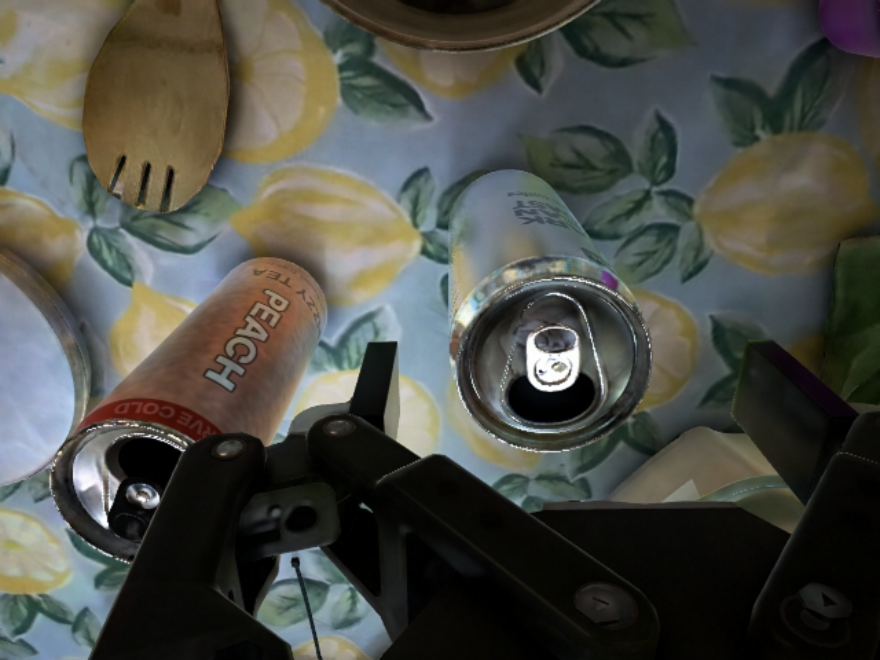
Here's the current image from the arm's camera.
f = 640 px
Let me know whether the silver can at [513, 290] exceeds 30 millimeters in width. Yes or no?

yes

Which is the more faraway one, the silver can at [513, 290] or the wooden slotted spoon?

the wooden slotted spoon

